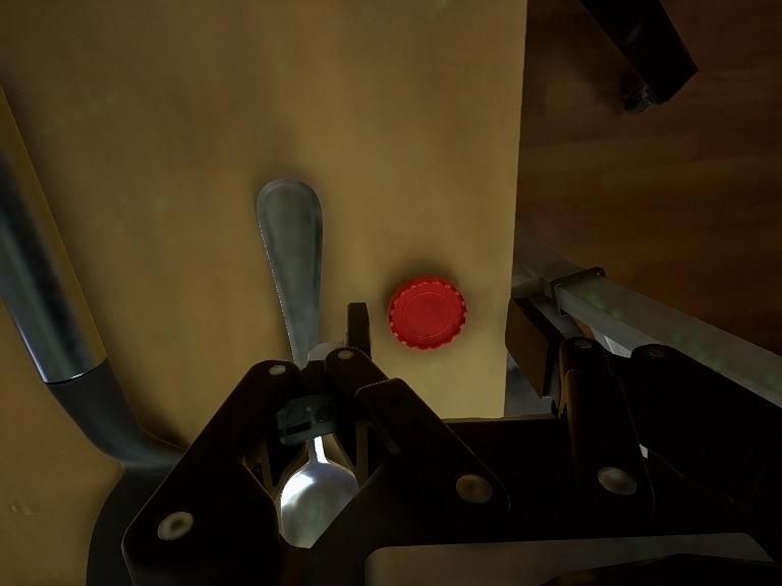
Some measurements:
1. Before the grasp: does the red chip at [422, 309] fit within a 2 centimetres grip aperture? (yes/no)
No
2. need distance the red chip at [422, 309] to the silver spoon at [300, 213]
6.1 centimetres
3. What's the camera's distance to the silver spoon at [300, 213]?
15.8 centimetres
